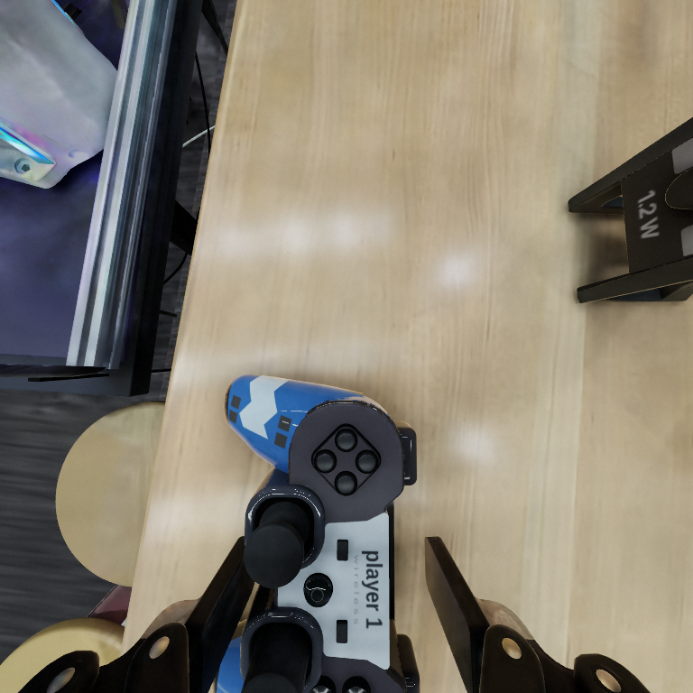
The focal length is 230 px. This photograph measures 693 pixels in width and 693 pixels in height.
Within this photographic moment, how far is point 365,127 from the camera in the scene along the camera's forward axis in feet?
0.46

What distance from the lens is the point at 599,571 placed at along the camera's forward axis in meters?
0.12

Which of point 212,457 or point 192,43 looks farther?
point 192,43

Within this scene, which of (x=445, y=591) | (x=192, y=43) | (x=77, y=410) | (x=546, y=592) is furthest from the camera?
(x=77, y=410)

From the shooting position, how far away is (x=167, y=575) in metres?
0.12

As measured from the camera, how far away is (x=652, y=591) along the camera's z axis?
4.85 inches

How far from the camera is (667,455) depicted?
12.8cm

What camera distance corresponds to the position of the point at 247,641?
0.08 m

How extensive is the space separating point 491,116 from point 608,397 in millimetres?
182

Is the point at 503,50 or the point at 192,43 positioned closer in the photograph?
the point at 503,50

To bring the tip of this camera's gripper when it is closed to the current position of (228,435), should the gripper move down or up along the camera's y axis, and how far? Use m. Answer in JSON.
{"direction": "up", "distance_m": 0.045}

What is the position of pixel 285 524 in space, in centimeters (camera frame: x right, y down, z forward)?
(-2.0, 5.8, 7.4)

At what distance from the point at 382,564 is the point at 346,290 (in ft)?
0.41

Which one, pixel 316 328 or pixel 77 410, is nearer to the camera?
pixel 316 328

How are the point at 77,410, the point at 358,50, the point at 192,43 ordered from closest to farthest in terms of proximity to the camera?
the point at 358,50
the point at 192,43
the point at 77,410

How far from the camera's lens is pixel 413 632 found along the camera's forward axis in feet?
0.40

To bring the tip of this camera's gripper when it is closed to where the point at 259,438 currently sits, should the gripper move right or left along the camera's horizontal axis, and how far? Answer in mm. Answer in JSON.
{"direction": "left", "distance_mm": 34}

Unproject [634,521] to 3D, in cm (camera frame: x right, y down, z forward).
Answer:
(15.9, 9.7, 12.6)

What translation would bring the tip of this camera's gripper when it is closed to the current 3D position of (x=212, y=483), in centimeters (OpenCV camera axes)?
(-7.1, -2.0, 1.3)

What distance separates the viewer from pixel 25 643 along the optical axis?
421mm

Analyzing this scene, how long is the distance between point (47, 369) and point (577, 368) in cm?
35.7

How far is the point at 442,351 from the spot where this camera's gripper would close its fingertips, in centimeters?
11.1

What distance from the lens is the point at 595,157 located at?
0.14m

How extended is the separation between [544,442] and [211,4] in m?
0.72

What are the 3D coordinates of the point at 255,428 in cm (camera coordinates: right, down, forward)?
(-3.9, 3.5, 9.8)

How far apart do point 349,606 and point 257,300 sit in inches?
5.63

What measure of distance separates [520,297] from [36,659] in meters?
0.94
